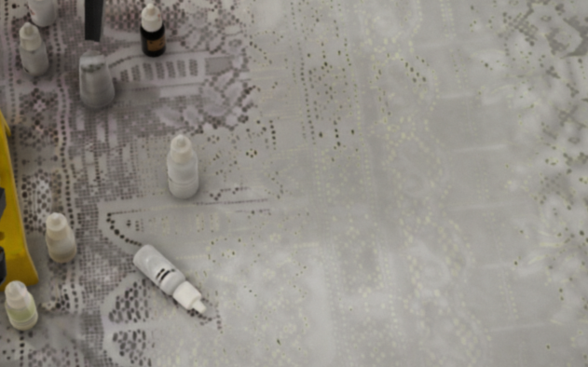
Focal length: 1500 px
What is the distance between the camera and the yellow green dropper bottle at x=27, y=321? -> approx. 1.24 metres
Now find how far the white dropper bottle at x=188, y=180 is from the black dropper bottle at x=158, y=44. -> approx. 0.15 metres
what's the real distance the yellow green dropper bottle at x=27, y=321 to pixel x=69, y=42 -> approx. 0.29 metres
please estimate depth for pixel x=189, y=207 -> approx. 1.32 metres
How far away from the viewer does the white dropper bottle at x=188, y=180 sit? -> approx. 1.29 metres
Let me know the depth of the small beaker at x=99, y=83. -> approx. 1.33 metres
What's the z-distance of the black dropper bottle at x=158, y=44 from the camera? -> approx. 1.37 metres
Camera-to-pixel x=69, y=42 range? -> approx. 1.40 metres
